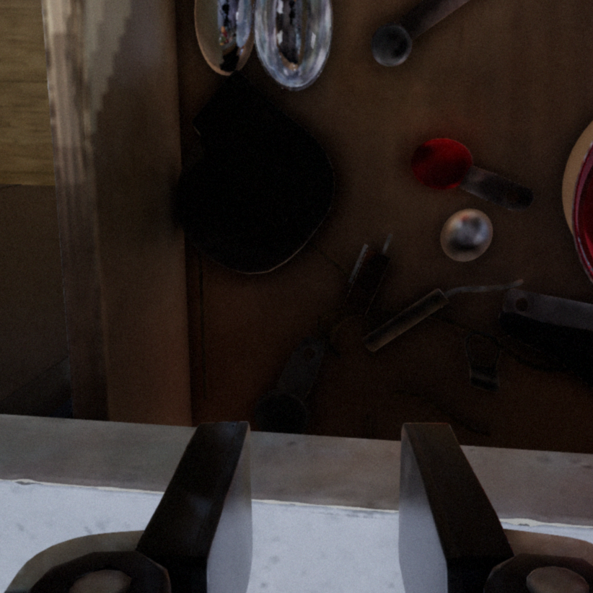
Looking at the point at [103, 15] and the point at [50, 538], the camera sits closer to the point at [50, 538].
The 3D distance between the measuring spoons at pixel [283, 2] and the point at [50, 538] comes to 8.3 inches.
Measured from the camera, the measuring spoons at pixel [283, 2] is 11.0 inches away.
